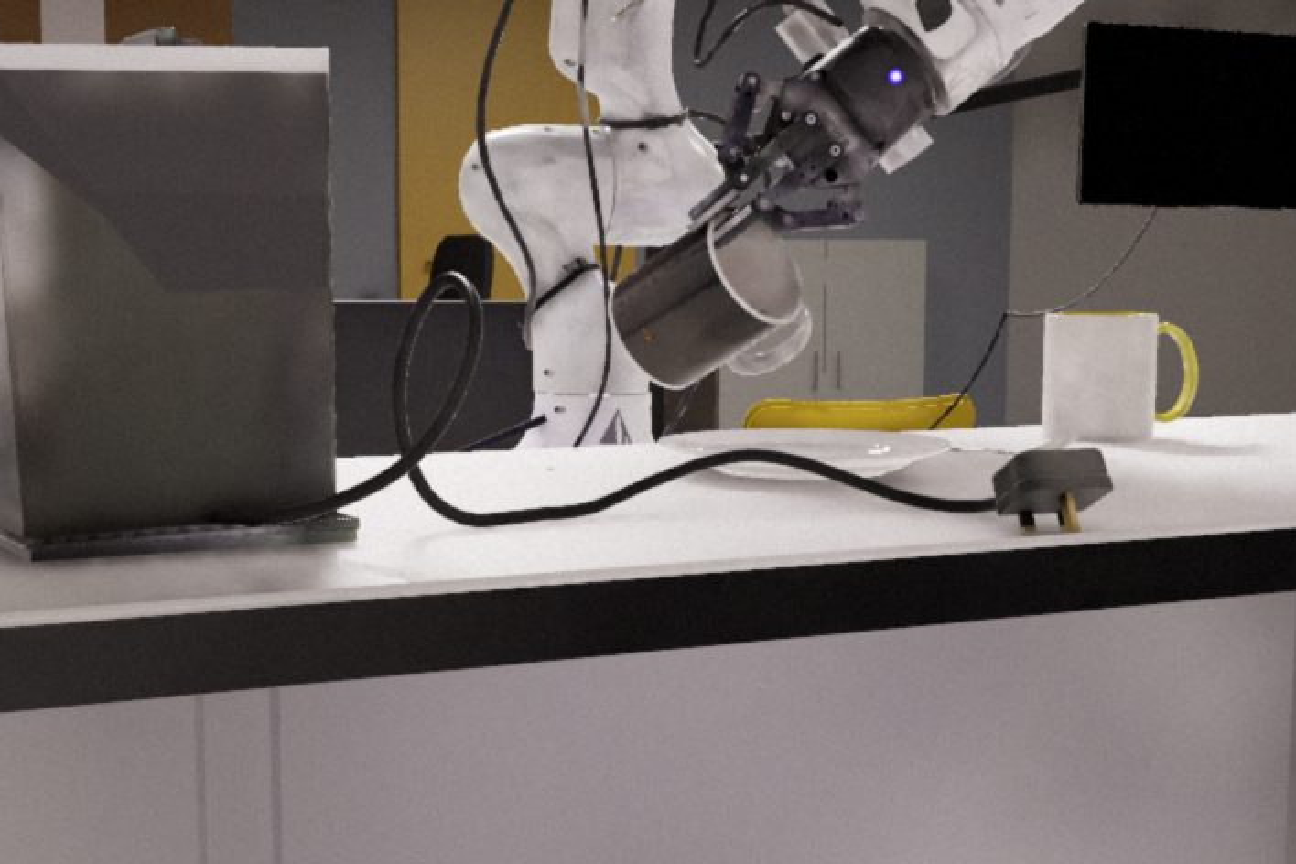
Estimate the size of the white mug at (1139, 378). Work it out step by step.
Real span ≈ 12.2 cm
Edges: (1043, 378), (1196, 378)
Span in the image = 1196 − 1043 = 153 px
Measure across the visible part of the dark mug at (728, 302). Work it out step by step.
Real span ≈ 13.0 cm
Edges: (633, 364), (794, 260)
Span in the image = √((794 − 633)² + (364 − 260)²) = 192 px
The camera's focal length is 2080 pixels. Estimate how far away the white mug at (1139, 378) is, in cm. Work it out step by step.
Distance from the camera = focal length × real span / span in the image = 2080 × 12.2 / 153 = 165.9 cm
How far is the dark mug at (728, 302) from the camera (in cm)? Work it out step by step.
Distance from the camera = focal length × real span / span in the image = 2080 × 13.0 / 192 = 140.8 cm
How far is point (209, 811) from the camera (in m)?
0.854
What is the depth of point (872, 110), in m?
1.346
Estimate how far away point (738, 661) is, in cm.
95.4
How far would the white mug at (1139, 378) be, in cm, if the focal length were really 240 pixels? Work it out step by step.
Distance from the camera = focal length × real span / span in the image = 240 × 12.2 / 153 = 19.1 cm
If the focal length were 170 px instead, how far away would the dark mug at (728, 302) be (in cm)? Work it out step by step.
Distance from the camera = focal length × real span / span in the image = 170 × 13.0 / 192 = 11.5 cm
